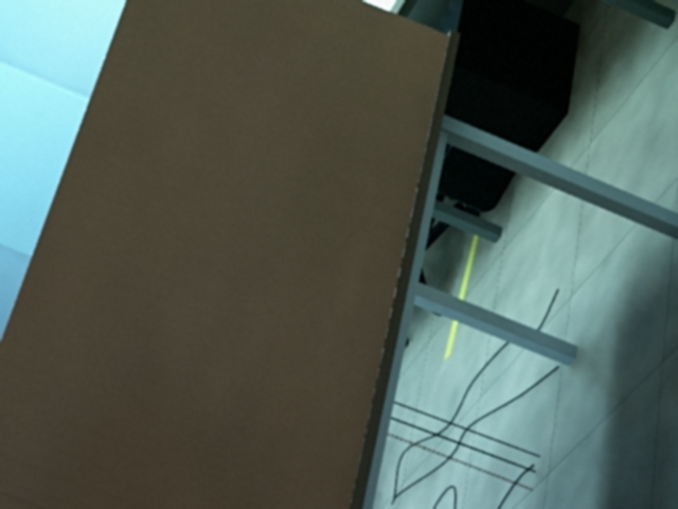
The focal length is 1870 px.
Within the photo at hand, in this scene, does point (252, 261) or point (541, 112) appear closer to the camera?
point (252, 261)

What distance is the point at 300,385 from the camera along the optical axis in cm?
382.5

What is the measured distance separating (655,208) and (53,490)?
1.780 meters

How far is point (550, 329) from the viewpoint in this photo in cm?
536.5

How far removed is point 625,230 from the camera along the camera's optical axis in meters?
5.077

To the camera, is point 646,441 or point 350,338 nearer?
point 350,338

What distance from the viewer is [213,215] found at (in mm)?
3970

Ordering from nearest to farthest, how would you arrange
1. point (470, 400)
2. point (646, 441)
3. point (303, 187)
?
point (303, 187), point (646, 441), point (470, 400)

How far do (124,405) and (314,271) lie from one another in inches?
22.27

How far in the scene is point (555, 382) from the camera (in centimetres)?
514.7

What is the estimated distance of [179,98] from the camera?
4106 millimetres

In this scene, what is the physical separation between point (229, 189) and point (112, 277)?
1.219 ft

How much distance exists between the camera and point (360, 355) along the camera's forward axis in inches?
154.39

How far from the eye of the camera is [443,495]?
5.731 m

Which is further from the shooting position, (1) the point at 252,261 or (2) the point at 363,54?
(2) the point at 363,54

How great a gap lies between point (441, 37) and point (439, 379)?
78.74 inches

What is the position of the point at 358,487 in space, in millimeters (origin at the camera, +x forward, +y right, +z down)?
(3742, 39, 465)

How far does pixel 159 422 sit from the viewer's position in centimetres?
365.4

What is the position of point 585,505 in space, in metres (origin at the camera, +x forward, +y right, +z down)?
(4.594, 0.605, 0.616)

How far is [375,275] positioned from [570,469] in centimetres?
102.8

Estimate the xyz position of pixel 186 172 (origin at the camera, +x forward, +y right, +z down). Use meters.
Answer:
(4.005, -0.326, -0.176)

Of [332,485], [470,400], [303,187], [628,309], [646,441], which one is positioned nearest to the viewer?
[332,485]

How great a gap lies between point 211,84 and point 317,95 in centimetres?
25.6
